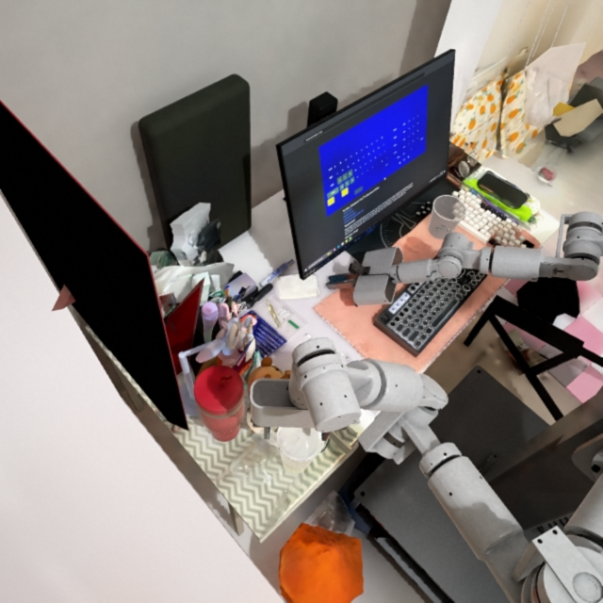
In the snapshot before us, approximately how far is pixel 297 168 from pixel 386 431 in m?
0.541

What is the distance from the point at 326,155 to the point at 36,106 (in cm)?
54.3

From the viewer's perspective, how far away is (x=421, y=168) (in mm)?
1344

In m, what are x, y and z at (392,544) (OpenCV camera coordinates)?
(0.256, 0.684, 1.454)

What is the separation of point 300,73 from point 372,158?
331mm

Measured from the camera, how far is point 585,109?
7.248ft

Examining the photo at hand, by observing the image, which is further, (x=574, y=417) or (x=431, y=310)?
(x=431, y=310)

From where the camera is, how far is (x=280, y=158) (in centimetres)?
100.2

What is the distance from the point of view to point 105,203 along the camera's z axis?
1142mm

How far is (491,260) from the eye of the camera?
1.140 m

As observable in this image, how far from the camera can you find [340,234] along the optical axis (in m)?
1.231

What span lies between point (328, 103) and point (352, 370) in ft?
2.594

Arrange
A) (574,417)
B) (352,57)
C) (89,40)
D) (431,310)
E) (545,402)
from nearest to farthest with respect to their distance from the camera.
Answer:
(89,40) < (574,417) < (431,310) < (352,57) < (545,402)

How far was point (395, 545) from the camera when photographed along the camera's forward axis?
4.764 ft

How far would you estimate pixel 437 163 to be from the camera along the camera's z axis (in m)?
1.387

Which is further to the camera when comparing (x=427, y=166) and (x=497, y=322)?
(x=497, y=322)

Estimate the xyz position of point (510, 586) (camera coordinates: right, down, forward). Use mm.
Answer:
(266, 364, 659)
